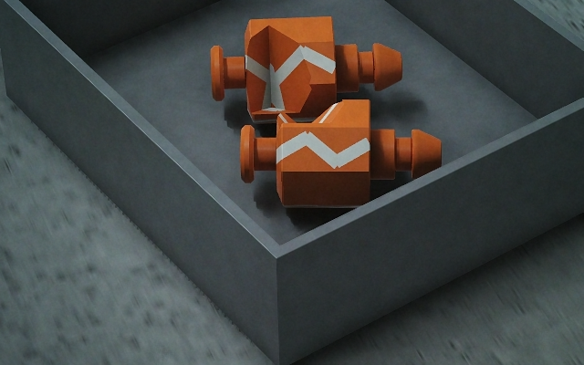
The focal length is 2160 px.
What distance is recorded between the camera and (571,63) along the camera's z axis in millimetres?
523

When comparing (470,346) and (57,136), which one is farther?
(57,136)

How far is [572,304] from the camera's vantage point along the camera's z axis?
50.0 centimetres

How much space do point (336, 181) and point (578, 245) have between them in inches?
2.39

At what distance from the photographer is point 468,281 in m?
0.506

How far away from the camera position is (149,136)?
0.495 meters

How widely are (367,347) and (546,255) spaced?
0.173 ft

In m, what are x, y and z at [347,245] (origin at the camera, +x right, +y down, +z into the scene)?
(0.012, 0.014, 0.475)

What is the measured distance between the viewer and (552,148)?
501 mm

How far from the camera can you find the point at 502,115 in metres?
0.546

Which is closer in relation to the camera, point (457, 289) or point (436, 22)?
point (457, 289)

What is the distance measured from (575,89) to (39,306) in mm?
139

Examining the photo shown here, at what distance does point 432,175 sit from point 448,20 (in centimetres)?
8.9

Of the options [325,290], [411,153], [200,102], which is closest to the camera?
[325,290]

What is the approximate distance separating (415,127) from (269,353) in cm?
8.6

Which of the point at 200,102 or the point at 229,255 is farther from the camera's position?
the point at 200,102

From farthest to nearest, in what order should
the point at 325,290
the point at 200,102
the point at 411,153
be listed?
the point at 200,102
the point at 411,153
the point at 325,290

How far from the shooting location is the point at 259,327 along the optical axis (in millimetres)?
485

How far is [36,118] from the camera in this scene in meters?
0.551

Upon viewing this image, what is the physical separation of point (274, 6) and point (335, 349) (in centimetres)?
12.7

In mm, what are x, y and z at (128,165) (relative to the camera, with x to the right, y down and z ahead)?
(-39, -4, 512)

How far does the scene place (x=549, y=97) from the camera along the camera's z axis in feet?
1.760

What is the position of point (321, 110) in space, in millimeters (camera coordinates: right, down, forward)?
(7, -18, 534)
